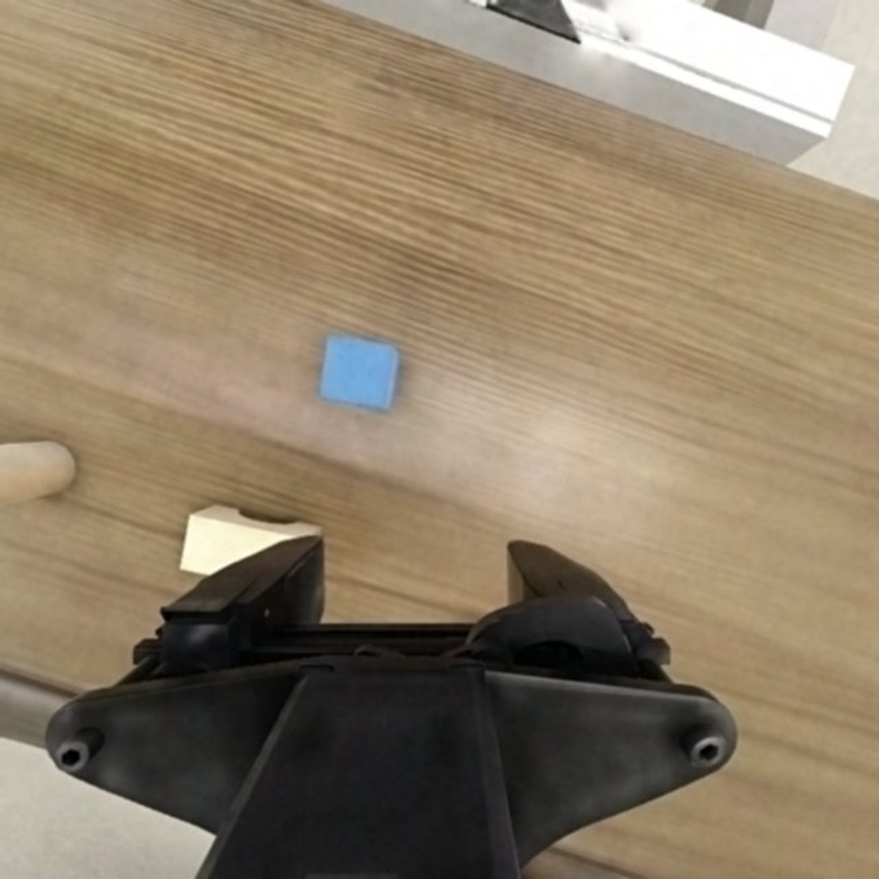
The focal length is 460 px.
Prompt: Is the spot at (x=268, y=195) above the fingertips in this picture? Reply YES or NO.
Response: YES.

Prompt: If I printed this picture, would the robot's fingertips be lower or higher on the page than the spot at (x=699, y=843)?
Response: In the picture, the robot's fingertips appear higher than the spot at (x=699, y=843).

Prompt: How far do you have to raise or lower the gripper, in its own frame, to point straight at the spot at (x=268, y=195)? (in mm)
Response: The TCP, moving up or down in the gripper frame to center on the spot at (x=268, y=195), needs to go 162 millimetres up.

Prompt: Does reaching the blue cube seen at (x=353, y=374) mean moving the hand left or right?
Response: The answer is left.

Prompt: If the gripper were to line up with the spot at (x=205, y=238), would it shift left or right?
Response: Left.

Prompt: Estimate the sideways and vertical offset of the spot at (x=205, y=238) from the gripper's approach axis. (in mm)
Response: The sideways and vertical offset from the gripper's axis to the spot at (x=205, y=238) is 120 millimetres left and 140 millimetres up.

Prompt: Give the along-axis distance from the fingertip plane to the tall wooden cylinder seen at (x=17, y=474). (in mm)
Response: 90 millimetres from the fingertips.

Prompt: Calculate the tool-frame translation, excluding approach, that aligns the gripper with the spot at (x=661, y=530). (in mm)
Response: In the gripper's frame, pointing the fingers straight at the spot at (x=661, y=530) calls for a shift of 132 millimetres right and 20 millimetres down.

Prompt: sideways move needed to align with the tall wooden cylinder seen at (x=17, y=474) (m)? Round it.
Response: Roughly 0.20 metres left.

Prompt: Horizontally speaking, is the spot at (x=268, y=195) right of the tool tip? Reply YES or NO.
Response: NO

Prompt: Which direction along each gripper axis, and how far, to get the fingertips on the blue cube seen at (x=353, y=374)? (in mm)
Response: Shift 30 millimetres left, 63 millimetres up and 71 millimetres forward.

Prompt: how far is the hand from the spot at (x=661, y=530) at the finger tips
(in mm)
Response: Estimated at 183 millimetres.

